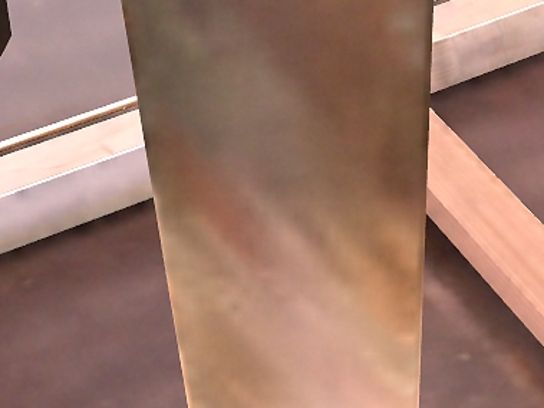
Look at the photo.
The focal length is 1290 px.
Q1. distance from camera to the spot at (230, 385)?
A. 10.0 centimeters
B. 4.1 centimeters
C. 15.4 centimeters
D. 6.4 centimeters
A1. A

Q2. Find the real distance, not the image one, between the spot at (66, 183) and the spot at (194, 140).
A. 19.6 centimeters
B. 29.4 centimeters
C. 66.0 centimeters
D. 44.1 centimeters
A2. C

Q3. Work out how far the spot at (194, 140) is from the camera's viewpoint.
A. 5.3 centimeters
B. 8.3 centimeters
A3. B

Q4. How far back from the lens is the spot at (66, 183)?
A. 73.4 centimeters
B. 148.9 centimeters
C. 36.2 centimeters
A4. A

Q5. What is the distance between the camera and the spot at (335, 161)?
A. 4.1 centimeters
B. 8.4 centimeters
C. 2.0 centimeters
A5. B

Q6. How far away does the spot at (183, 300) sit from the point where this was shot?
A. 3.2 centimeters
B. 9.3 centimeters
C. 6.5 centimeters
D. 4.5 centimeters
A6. B

